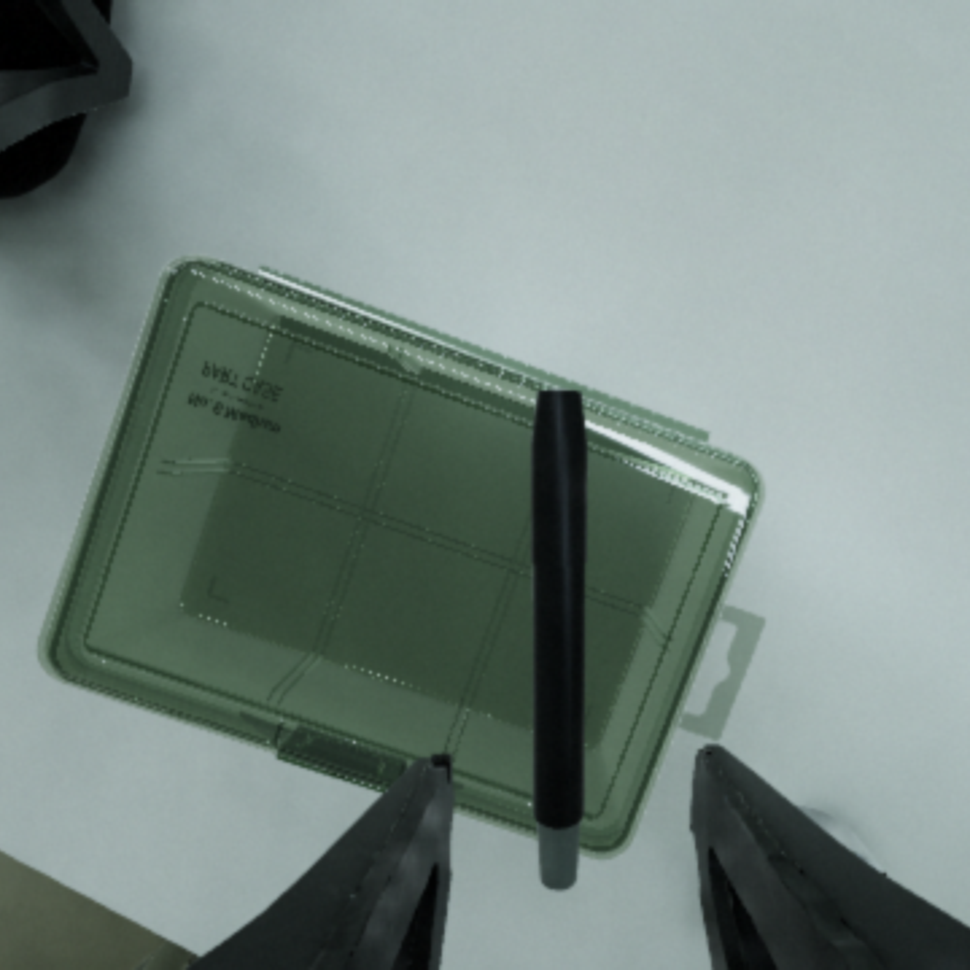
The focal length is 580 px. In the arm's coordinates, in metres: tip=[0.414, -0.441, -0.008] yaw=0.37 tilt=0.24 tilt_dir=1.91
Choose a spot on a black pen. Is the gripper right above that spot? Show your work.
Black pen: at (567, 505)
Spot straight below the gripper: (564, 669)
Offset right in the image ≈ 0.001 m
Offset up in the image ≈ 0.039 m
Image right, in the arm's axes = (cos(yaw), sin(yaw)) = (cos(0.37), sin(0.37)) = (0.932, 0.362)
Image up, in the arm's axes = (-sin(yaw), cos(yaw)) = (-0.362, 0.932)
Move = offset right × image right + offset up × image up = 0.001 × (0.932, 0.362) + 0.039 × (-0.362, 0.932) = (-0.013, 0.037) m
Goal = tip + move = (0.414, -0.441) + (-0.013, 0.037) = (0.401, -0.404) m
Length of the move = √((-0.013)² + 0.037²) = 0.039 m
Lined up (within 0.02 m)? 0.039 ≥ 0.02, so no
